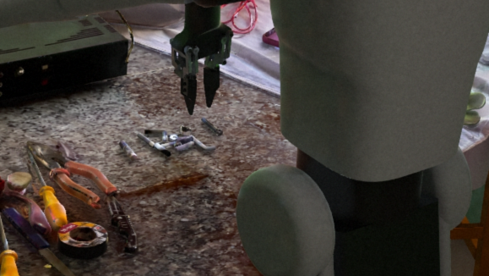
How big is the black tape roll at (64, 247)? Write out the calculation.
Actual size ≈ 6.3 cm
Edge pixels: (57, 240), (107, 240)
Size in the image = 107 − 57 = 50 px
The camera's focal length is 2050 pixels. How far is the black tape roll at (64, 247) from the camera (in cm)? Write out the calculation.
Distance from the camera = focal length × actual size / size in the image = 2050 × 6.3 / 50 = 258.3 cm
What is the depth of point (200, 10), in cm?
279.2
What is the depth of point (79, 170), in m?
2.79
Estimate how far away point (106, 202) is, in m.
2.75
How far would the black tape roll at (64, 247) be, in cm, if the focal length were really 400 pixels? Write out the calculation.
Distance from the camera = focal length × actual size / size in the image = 400 × 6.3 / 50 = 50.4 cm
